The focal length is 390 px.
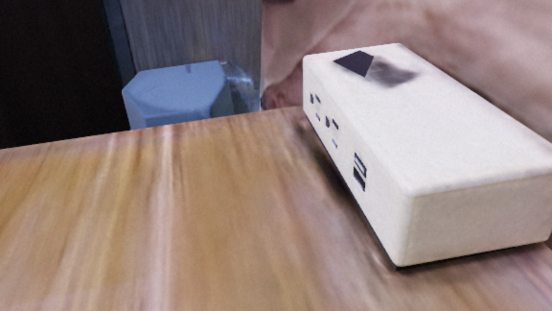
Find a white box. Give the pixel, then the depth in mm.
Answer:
(411, 168), 159 mm

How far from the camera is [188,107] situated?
1175 mm

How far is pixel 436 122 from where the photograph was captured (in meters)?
0.185

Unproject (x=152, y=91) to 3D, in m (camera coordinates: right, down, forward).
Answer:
(-0.427, -0.222, 1.276)

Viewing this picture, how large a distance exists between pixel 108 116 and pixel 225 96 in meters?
0.558

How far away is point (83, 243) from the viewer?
193 millimetres

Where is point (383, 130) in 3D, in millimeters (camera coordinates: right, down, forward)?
(48, -13, 181)

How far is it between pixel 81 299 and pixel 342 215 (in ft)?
0.418

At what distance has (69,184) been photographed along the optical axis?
0.751 feet

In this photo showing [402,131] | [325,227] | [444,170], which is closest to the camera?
[444,170]

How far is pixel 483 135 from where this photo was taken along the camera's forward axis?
0.175 m

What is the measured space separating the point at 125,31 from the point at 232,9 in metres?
0.429

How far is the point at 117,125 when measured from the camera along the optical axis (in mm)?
1566

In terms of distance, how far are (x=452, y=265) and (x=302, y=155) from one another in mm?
100

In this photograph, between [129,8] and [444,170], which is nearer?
[444,170]

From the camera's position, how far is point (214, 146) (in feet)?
0.847

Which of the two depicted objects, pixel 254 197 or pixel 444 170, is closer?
pixel 444 170

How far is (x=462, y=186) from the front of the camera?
0.502 feet
